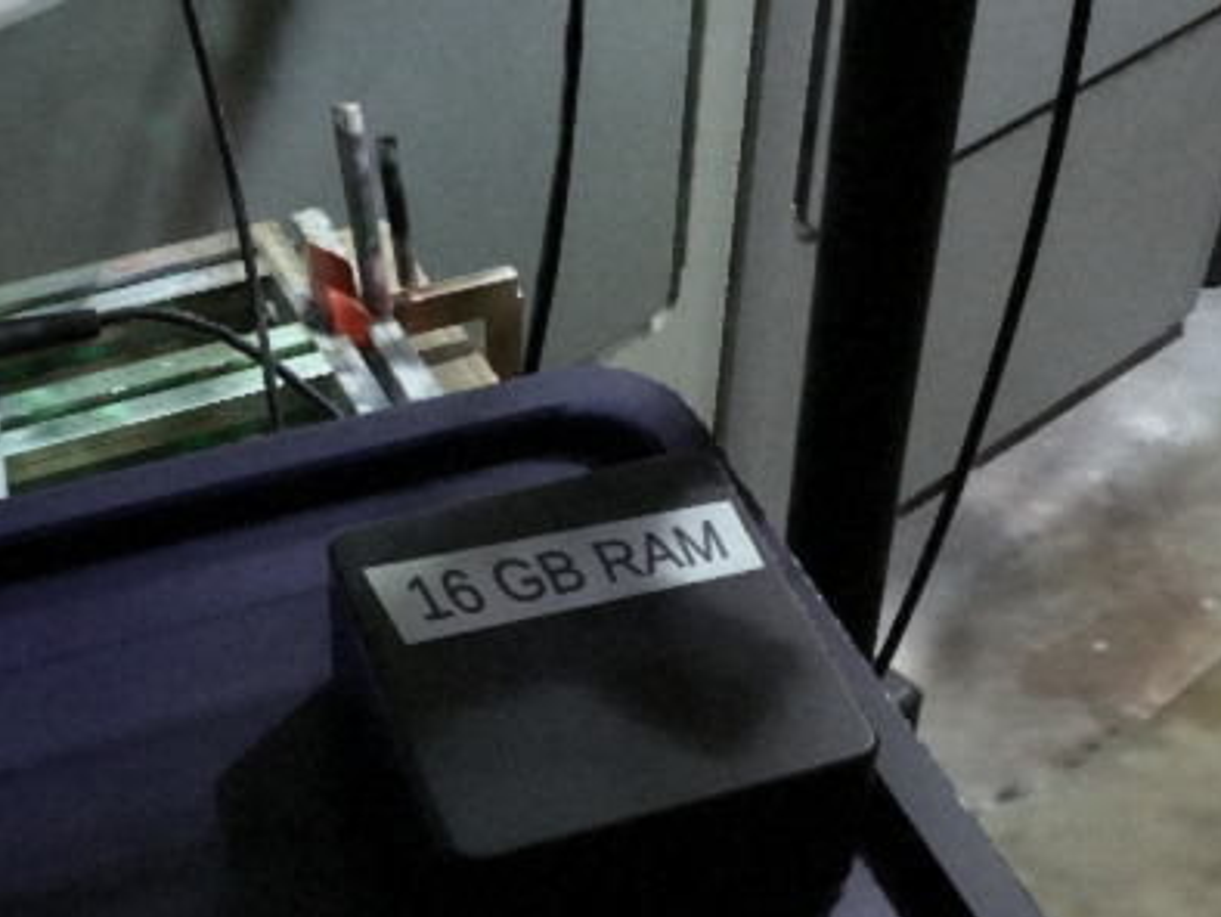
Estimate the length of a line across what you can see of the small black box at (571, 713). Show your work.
Actual span ≈ 12.0 cm
Opposite edges: (369, 771), (823, 642)
Span in pixels = sqrt((823 - 369)^2 + (771 - 642)^2) = 472 px
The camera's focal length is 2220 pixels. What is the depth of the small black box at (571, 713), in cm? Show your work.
Depth = focal length * actual span / span in pixels = 2220 * 12.0 / 472 = 56.4 cm
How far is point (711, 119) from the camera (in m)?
1.505
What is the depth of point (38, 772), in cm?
59.6
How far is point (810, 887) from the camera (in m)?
0.567
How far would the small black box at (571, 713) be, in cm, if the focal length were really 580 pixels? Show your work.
Depth = focal length * actual span / span in pixels = 580 * 12.0 / 472 = 14.7 cm
